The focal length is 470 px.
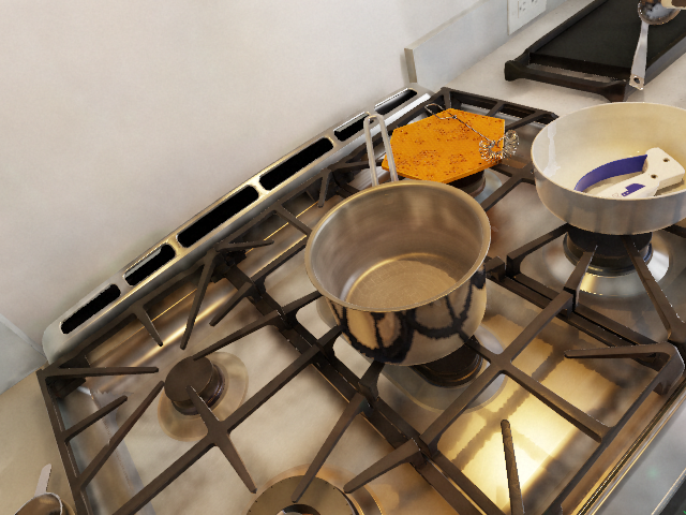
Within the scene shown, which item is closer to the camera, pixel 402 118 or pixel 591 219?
pixel 591 219

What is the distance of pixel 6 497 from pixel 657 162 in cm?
82.5

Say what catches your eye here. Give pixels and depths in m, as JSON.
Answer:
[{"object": "steel utensil", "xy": [646, 8], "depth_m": 0.842}, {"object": "steel pot", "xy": [374, 247], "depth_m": 0.546}]

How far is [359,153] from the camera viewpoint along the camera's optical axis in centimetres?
75.2

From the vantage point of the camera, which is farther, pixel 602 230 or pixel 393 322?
pixel 602 230

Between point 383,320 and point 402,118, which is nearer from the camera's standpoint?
point 383,320

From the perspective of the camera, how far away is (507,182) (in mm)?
610

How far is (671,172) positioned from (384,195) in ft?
1.040

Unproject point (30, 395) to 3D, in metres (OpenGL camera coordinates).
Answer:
(-0.423, -0.187, -0.624)

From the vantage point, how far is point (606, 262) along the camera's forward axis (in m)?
0.544

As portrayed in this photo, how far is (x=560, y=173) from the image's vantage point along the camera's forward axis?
59.0cm

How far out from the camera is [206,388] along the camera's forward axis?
0.552 metres

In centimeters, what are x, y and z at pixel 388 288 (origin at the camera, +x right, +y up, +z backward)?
(5.1, -3.4, -52.8)

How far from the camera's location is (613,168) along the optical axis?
21.65 inches

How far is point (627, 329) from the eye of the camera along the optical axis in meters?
0.459

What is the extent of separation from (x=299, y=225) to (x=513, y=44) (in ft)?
2.129

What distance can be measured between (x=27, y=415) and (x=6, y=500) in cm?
11.0

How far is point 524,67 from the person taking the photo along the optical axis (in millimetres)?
844
